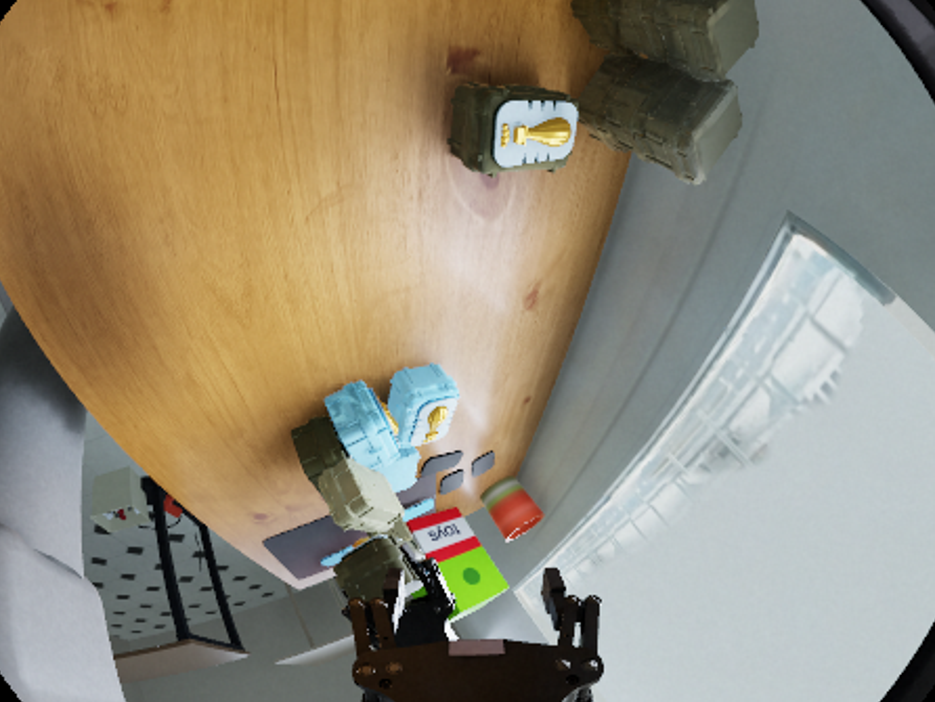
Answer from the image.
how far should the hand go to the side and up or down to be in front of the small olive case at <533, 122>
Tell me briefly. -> Roughly 4.7 centimeters right and 27.3 centimeters up.
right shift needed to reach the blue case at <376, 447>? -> No.
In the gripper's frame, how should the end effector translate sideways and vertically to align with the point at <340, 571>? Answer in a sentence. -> The in-plane displacement from the gripper axis to the point at <340, 571> amounts to 11.6 centimeters left and 9.7 centimeters down.
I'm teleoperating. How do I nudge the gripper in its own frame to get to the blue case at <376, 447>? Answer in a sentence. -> Move 9.7 centimeters left, 1.5 centimeters down and 23.3 centimeters forward.
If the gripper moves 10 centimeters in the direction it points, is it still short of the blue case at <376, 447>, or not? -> Yes.
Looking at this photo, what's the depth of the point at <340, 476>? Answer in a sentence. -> The point at <340, 476> sits about 37.6 centimeters away.
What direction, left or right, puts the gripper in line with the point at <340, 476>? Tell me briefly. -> Going by the photo, left.
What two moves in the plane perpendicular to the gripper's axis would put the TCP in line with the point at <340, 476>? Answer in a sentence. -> To line the gripper up with the point at <340, 476> in its own frame, it should move 13.1 centimeters left and 3.8 centimeters down.
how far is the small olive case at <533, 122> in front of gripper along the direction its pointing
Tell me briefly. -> 11.6 centimeters or so.
